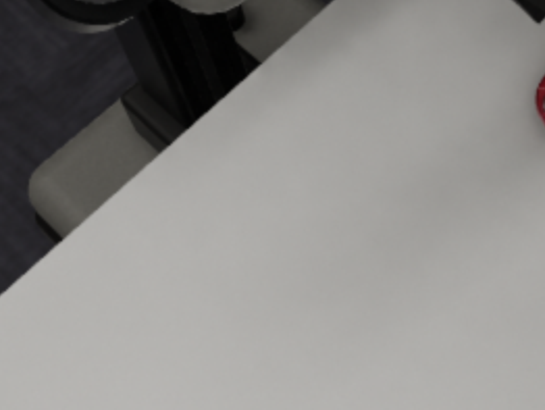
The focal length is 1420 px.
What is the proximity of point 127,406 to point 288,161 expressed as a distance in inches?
9.38

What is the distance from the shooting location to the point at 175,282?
1138 mm

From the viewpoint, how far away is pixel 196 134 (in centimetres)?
119.9

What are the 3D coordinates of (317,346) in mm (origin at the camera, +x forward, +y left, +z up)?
(1091, -34, -108)

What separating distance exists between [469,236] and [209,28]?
2.020ft

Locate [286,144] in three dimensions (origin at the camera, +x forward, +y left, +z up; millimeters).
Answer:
(1179, -11, 50)

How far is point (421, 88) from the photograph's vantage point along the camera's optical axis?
118.2cm

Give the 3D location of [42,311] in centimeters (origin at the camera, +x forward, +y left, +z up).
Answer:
(114.7, 18.3, -8.4)

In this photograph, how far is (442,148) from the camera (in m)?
1.152

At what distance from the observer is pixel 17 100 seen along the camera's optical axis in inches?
85.21

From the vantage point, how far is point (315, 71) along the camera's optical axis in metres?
1.208

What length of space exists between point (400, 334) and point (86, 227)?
278 millimetres

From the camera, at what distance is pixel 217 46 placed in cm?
167.2

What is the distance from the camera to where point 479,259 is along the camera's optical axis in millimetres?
1101

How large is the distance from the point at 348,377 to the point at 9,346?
27.2 centimetres

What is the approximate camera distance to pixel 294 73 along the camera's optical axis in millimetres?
1210
